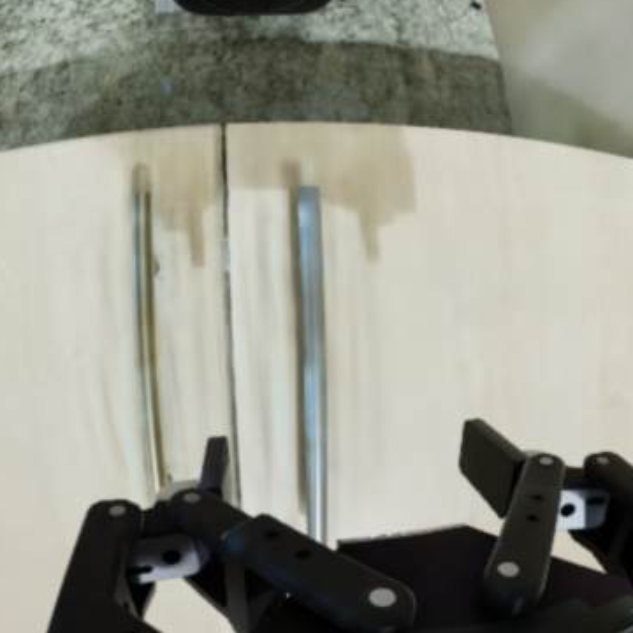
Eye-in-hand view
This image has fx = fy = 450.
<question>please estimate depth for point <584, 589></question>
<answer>66 mm</answer>
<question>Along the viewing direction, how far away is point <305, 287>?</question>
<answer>231 mm</answer>
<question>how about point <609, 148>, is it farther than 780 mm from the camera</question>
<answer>no</answer>
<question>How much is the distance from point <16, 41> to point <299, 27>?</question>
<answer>435 mm</answer>
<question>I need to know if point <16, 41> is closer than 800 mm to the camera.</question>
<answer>yes</answer>
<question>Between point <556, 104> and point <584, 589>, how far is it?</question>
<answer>594 mm</answer>
